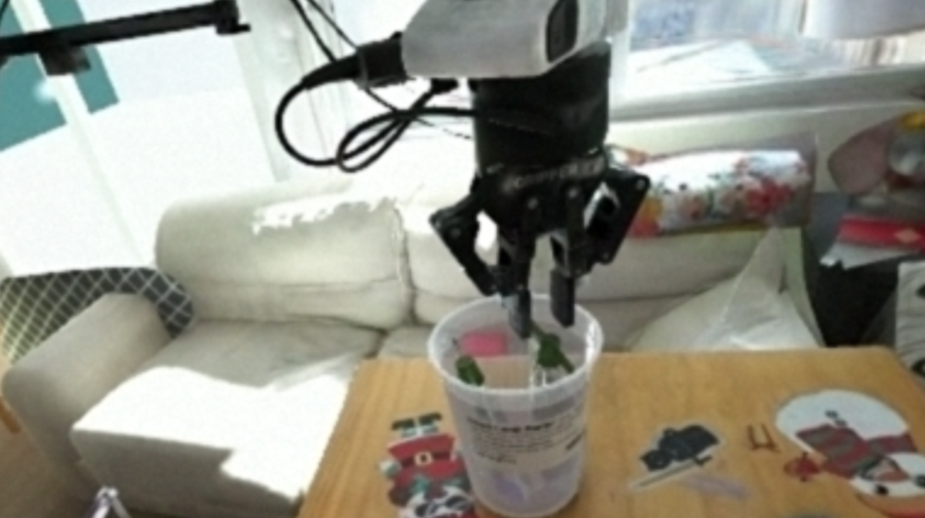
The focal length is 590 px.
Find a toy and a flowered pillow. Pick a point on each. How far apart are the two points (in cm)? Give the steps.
Toy: at (911, 164), depth ≈ 129.4 cm
Flowered pillow: at (721, 183), depth ≈ 136.9 cm
Offset across the image ≈ 37.5 cm
Depth offset = 136.9 - 129.4 = 7.5 cm
Total distance = √(offset across the image² + depth offset²) = √(37.5² + 7.5²) = 38.2 cm
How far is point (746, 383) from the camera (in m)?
0.529
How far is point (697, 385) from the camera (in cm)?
53.7
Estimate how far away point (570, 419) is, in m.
0.391
